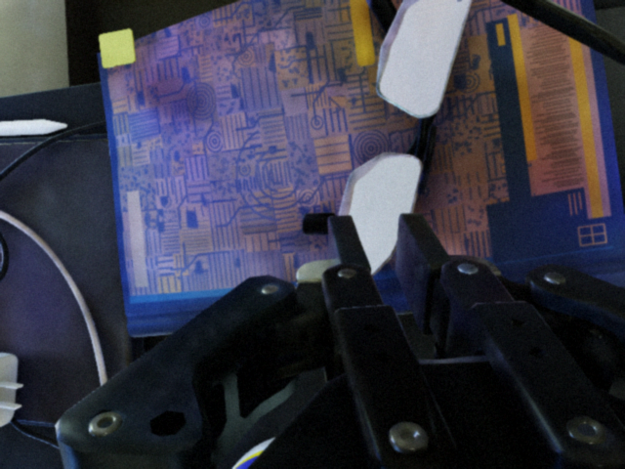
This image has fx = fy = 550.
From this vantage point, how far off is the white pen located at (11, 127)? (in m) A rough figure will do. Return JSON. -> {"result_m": 0.35}
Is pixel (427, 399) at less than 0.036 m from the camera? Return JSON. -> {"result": false}
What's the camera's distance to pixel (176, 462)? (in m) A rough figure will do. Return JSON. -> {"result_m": 0.08}
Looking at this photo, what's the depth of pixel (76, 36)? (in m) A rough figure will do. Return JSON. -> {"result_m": 1.07}
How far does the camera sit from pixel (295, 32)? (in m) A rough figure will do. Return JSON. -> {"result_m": 0.26}
